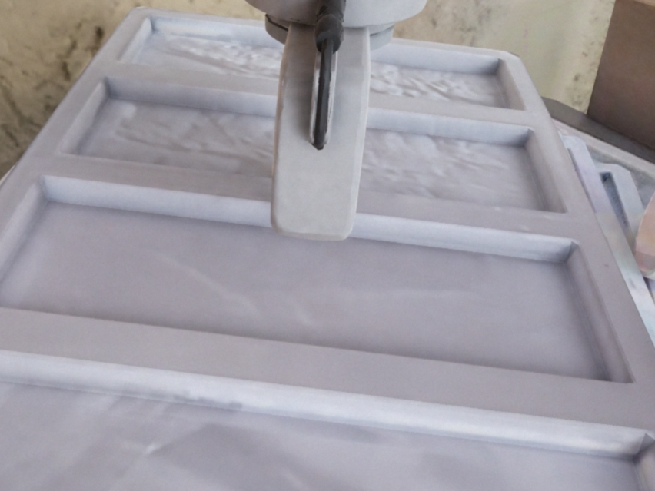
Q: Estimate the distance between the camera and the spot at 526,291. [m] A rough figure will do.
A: 0.39
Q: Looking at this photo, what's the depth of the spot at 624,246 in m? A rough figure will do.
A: 0.58
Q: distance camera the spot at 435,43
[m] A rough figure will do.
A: 0.63
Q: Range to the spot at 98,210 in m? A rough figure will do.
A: 0.40
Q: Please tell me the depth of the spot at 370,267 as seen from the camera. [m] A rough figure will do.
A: 0.39
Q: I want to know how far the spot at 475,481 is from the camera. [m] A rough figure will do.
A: 0.29
